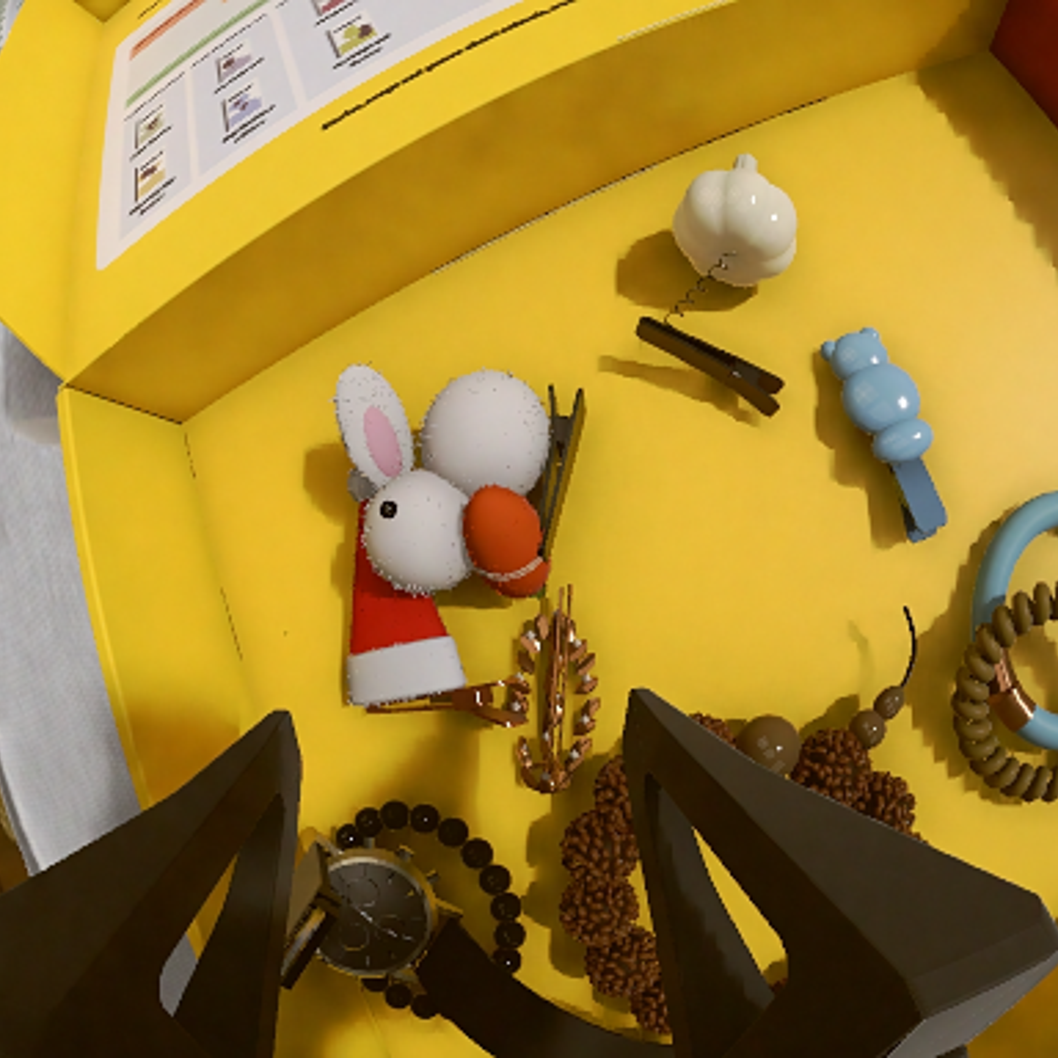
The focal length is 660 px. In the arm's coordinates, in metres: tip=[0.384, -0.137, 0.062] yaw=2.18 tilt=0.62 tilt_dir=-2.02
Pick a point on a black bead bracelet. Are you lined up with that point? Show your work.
Black bead bracelet: at (389, 816)
Going straight down, the gripper lands at: (538, 671)
Gap right in the picture ≈ -0.040 m
Gap up in the picture ≈ -0.040 m
Picture right, in the arm's axes = (cos(yaw), sin(yaw)) = (cos(2.18), sin(2.18)) = (-0.572, 0.820)
Picture up, in the arm's axes = (-sin(yaw), cos(yaw)) = (-0.820, -0.572)
Move = gap right × picture right + gap up × picture up = -0.040 × (-0.572, 0.820) + (-0.040) × (-0.820, -0.572) = (0.056, -0.010) m
Goal = tip + move = (0.384, -0.137) + (0.056, -0.010) = (0.440, -0.147) m
Distance to move = √(0.056² + (-0.010)²) = 0.057 m
Lined up (within 0.02 m)? 0.057 ≥ 0.02, so no
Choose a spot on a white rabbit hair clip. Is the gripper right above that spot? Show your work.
White rabbit hair clip: at (436, 519)
Going straight down, the gripper lands at: (538, 671)
Gap right in the picture ≈ -0.015 m
Gap up in the picture ≈ 0.040 m
Picture right, in the arm's axes = (cos(yaw), sin(yaw)) = (cos(2.18), sin(2.18)) = (-0.572, 0.820)
Picture up, in the arm's axes = (-sin(yaw), cos(yaw)) = (-0.820, -0.572)
Move = gap right × picture right + gap up × picture up = -0.015 × (-0.572, 0.820) + 0.040 × (-0.820, -0.572) = (-0.024, -0.035) m
Goal = tip + move = (0.384, -0.137) + (-0.024, -0.035) = (0.360, -0.172) m
Distance to move = √((-0.024)² + (-0.035)²) = 0.042 m
Lined up (within 0.02 m)? 0.042 ≥ 0.02, so no
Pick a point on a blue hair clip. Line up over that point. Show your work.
Blue hair clip: at (874, 398)
Going straight down, the gripper lands at: (538, 671)
Gap right in the picture ≈ 0.092 m
Gap up in the picture ≈ 0.064 m
Picture right, in the arm's axes = (cos(yaw), sin(yaw)) = (cos(2.18), sin(2.18)) = (-0.572, 0.820)
Picture up, in the arm's axes = (-sin(yaw), cos(yaw)) = (-0.820, -0.572)
Move = gap right × picture right + gap up × picture up = 0.092 × (-0.572, 0.820) + 0.064 × (-0.820, -0.572) = (-0.105, 0.039) m
Goal = tip + move = (0.384, -0.137) + (-0.105, 0.039) = (0.279, -0.098) m
Distance to move = √((-0.105)² + 0.039²) = 0.112 m
Lined up to begin with (within 0.02 m)? 0.112 ≥ 0.02, so no
